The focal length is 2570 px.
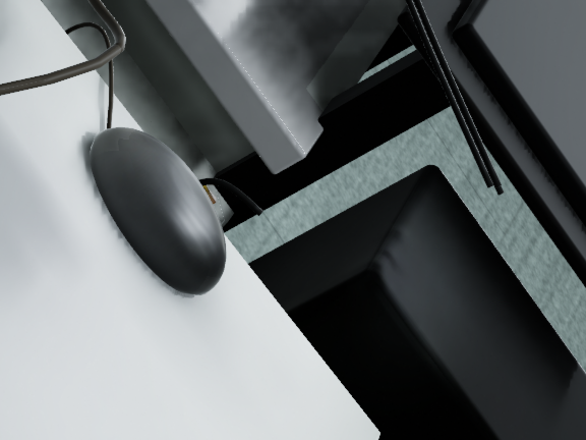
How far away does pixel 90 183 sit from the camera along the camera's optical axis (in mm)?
1446

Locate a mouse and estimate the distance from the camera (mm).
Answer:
(156, 194), 1440 mm

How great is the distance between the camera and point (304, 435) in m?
1.513

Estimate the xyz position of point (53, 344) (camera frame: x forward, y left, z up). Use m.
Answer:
(1.357, 0.126, -0.066)

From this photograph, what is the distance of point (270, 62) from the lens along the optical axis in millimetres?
1845

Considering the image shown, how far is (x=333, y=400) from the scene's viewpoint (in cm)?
155.4

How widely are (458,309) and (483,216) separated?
175.1cm

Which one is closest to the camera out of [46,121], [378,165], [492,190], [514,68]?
[46,121]

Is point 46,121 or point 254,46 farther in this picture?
point 254,46

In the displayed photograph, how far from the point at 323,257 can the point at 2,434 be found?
0.558 m

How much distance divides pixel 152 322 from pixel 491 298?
0.450 m

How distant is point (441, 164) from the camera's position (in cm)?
349.3

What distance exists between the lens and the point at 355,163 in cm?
330.4

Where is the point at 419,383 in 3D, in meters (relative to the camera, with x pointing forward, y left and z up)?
(1.740, -0.086, -0.110)

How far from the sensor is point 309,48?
6.235 ft

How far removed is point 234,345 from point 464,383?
0.296 meters

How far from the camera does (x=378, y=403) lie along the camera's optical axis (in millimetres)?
1758

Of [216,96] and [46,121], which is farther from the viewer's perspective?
[216,96]
